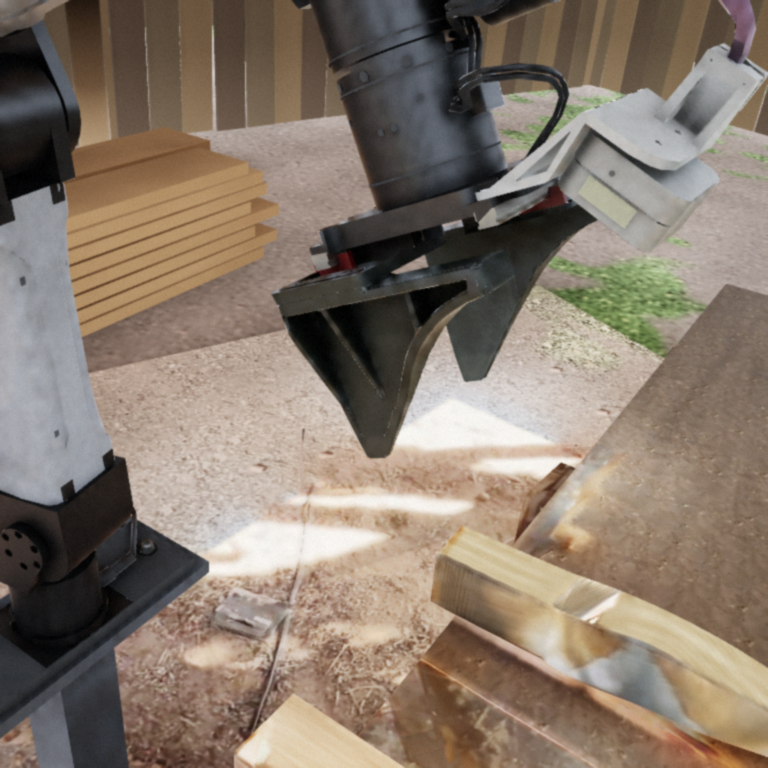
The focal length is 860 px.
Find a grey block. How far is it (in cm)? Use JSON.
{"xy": [258, 619], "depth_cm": 166.1}
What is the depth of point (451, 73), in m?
0.32
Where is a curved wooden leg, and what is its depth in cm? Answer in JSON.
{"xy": [472, 566], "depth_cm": 68.5}
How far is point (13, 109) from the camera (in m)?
0.44
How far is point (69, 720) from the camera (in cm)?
67.2
